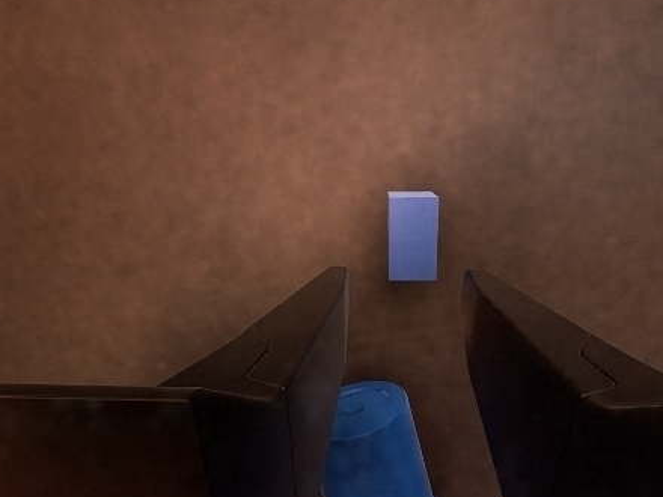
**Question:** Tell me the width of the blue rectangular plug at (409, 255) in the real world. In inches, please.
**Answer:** 0.5 in

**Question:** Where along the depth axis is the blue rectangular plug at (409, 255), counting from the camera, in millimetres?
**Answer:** 129 mm

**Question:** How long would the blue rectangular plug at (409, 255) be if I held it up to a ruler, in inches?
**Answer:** 0.9 in

